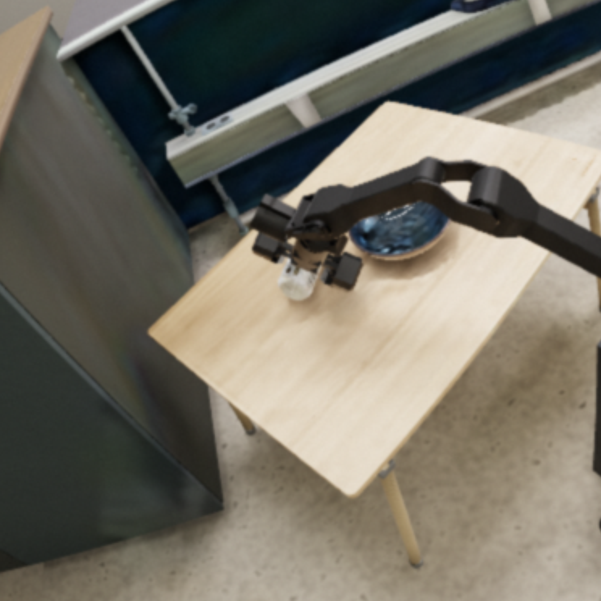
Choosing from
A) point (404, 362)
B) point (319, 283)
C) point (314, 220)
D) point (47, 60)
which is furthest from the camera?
point (47, 60)

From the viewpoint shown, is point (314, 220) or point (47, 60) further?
point (47, 60)

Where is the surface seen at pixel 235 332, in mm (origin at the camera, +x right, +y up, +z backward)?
(-123, -60, -1206)

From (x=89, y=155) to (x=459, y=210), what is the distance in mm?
1118

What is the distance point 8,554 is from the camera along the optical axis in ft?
4.874

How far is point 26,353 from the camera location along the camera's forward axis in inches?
39.85

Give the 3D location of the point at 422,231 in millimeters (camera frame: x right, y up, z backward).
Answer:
(229, 126, -1183)

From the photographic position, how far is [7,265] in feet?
3.173

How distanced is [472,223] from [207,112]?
129.2 cm

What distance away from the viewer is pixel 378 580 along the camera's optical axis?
4.061ft

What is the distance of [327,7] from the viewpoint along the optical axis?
5.687 ft

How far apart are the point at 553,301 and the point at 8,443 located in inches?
50.58

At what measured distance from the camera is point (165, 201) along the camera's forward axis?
84.58 inches

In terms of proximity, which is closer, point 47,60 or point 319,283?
point 319,283

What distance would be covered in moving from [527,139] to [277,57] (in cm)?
87.2

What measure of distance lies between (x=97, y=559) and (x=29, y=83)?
1.198 m

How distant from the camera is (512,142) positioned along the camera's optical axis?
125.6 cm

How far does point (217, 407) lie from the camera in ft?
5.579

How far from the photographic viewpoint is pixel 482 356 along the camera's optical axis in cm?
150.2

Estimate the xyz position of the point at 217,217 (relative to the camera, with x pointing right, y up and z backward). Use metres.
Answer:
(-0.297, 0.298, -2.276)

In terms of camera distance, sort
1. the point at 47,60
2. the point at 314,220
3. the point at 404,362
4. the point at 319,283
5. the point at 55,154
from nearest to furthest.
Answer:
the point at 314,220
the point at 404,362
the point at 319,283
the point at 55,154
the point at 47,60

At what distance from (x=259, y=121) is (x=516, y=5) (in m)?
0.855

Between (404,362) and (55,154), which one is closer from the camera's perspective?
(404,362)
